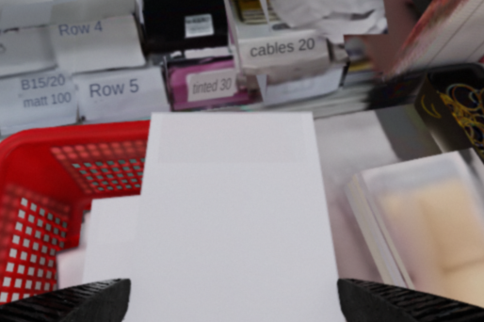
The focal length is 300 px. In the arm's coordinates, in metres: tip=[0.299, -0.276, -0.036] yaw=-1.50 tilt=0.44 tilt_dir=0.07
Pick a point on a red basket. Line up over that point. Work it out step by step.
Red basket: at (20, 170)
Where the gripper would land: (231, 283)
Gap right in the picture ≈ -0.134 m
Gap up in the picture ≈ 0.064 m
Picture right, in the arm's axes = (cos(yaw), sin(yaw)) = (cos(-1.50), sin(-1.50)) = (0.071, -0.997)
Picture up, in the arm's axes = (-sin(yaw), cos(yaw)) = (0.997, 0.071)
Move = gap right · picture right + gap up · picture up = -0.134 · (0.071, -0.997) + 0.064 · (0.997, 0.071) = (0.054, 0.138) m
Target = tip + move = (0.299, -0.276) + (0.054, 0.138) = (0.353, -0.138) m
Length of the move = √(0.054² + 0.138²) = 0.148 m
Lined up to begin with (within 0.02 m)? 0.148 ≥ 0.02, so no
